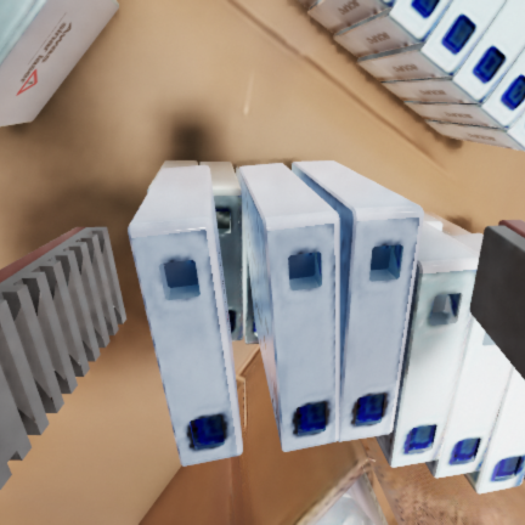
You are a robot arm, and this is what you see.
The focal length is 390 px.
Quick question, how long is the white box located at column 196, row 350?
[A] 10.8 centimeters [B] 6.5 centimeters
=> A
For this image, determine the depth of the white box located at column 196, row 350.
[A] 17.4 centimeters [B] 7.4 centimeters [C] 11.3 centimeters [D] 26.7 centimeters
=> C
